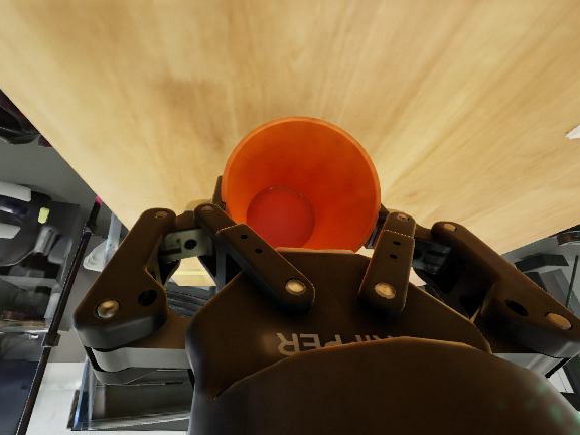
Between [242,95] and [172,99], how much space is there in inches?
1.81

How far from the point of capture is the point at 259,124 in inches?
7.69

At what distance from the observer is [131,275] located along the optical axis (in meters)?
0.074

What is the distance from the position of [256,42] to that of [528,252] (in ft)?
2.287

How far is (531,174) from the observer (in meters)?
0.290

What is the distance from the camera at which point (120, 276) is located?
0.239 feet

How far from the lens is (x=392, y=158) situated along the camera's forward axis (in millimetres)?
247

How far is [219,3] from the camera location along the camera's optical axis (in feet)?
0.412

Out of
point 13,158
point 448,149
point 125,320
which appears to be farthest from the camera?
point 13,158

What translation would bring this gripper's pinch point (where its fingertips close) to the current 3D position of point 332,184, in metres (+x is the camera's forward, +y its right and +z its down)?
(0.004, 0.028, -0.002)

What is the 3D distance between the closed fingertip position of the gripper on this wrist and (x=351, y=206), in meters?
0.041

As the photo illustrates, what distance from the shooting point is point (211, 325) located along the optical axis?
6.8 centimetres

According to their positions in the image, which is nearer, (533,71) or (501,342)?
(501,342)

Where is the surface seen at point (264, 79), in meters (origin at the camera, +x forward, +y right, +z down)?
(0.164, -0.017, -0.085)

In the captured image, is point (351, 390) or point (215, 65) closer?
point (351, 390)

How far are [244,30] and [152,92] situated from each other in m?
0.070

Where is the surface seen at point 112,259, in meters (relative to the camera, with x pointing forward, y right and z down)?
(0.078, -0.057, 0.013)

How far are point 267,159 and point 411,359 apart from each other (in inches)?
5.56

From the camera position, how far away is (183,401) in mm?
715

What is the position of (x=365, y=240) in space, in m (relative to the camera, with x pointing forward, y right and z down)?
(0.132, 0.034, 0.011)

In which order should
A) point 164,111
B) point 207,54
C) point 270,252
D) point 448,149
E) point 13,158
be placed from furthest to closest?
point 13,158, point 448,149, point 164,111, point 207,54, point 270,252

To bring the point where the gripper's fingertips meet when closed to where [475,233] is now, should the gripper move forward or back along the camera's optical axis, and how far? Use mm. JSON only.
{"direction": "forward", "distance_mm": 246}

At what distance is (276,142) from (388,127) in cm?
10.3

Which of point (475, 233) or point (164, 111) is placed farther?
point (475, 233)

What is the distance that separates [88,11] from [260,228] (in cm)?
15.8

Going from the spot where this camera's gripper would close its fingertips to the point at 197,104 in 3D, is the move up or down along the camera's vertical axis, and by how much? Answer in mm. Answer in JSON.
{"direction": "up", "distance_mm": 57}

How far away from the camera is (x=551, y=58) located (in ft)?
0.581
